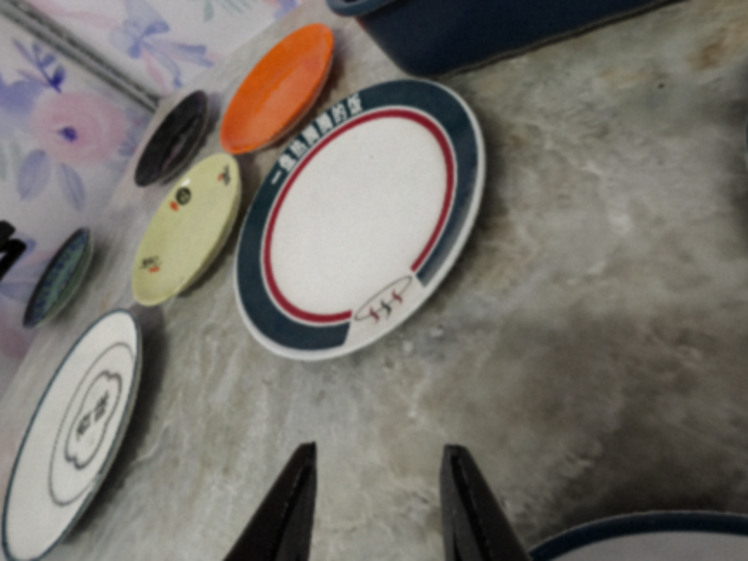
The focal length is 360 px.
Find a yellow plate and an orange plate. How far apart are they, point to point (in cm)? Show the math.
Yellow plate: at (168, 267), depth ≈ 33.9 cm
Orange plate: at (267, 115), depth ≈ 35.9 cm
Offset across the image ≈ 17.4 cm
Depth offset = 35.9 - 33.9 = 2.0 cm
Straight-line distance = √(offset across the image² + depth offset²) = √(17.4² + 2.0²) = 17.5 cm
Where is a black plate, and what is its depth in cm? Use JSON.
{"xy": [175, 128], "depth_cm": 52.0}
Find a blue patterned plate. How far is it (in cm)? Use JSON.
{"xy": [56, 281], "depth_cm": 54.0}
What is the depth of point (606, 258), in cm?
13.5
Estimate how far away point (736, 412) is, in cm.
10.0
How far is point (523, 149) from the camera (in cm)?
17.6
